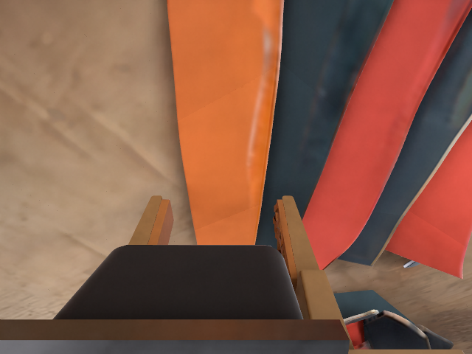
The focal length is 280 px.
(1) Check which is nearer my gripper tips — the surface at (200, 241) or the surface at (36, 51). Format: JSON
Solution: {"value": "surface at (200, 241)"}
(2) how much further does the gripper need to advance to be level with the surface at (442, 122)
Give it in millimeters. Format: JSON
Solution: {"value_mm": 9}
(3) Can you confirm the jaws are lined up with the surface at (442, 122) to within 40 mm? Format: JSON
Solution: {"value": false}
